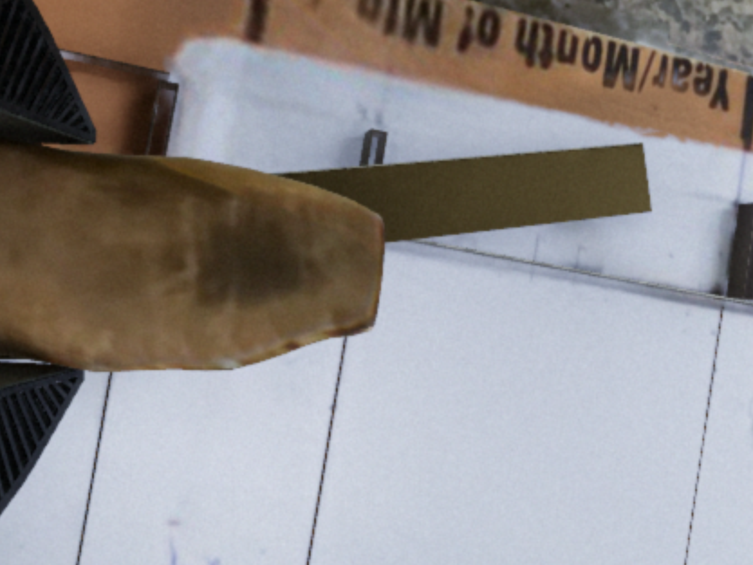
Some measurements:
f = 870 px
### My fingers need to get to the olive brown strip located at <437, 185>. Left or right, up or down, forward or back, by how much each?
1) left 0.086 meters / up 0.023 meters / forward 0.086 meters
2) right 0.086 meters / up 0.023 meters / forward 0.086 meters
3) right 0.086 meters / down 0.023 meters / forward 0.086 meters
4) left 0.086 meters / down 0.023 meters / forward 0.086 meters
2

